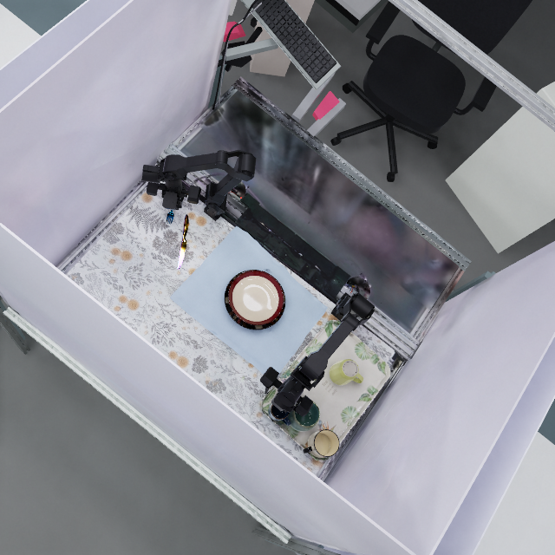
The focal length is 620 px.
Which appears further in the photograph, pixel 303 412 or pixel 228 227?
pixel 228 227

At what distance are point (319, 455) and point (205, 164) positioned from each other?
3.387ft

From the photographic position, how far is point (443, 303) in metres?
2.46

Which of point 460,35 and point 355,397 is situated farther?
point 355,397

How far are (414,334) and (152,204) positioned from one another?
110.5cm

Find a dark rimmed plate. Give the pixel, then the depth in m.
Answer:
(255,328), 2.212 m

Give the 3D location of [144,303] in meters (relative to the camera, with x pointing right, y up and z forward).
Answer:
(-0.466, -0.093, 2.176)

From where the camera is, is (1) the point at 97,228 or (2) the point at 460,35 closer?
(2) the point at 460,35

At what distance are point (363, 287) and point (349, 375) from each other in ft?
1.51

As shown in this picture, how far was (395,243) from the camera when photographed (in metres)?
2.49

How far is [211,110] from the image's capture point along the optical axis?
2.49m

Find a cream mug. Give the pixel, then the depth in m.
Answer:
(324, 442), 2.160 m

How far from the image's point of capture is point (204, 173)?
2.40 metres

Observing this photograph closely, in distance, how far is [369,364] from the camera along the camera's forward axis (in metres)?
2.29

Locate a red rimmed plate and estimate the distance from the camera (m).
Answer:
(263, 299), 2.258 m

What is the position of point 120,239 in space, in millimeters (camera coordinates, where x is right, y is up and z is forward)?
(-564, 135, 2227)

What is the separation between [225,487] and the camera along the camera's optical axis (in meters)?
2.10

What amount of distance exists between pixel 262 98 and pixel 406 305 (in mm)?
1031

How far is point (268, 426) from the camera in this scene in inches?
84.36

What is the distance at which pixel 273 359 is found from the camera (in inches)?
87.36

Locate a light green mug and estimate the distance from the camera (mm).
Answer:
[340, 375], 2156 mm
